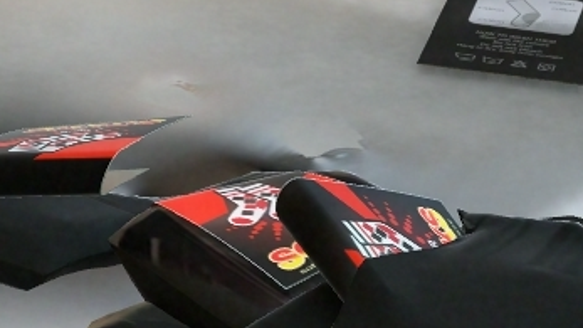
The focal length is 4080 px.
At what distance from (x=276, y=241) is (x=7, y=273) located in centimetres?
9.2

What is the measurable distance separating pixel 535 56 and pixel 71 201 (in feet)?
0.85

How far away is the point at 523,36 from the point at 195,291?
1.044ft

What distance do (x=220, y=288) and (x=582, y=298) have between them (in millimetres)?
132

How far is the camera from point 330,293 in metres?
1.29

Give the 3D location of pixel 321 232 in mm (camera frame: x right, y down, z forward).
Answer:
(9, 22, 1280)

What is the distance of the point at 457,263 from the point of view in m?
1.29

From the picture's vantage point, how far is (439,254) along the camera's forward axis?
1.30 metres

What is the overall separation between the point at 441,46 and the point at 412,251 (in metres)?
0.33

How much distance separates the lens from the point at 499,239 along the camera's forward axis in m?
1.31

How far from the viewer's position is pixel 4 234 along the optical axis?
1.38 metres

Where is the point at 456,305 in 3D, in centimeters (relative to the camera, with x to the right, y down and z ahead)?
(5.1, 4.4, 126.0)

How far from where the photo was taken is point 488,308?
1259 mm

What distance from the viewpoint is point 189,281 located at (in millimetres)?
1346

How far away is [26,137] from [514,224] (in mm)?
182

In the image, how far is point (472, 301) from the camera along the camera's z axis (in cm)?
126.3

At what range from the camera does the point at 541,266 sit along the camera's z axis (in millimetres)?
1289

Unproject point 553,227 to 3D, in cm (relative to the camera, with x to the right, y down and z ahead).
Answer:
(8.5, 2.1, 132.9)
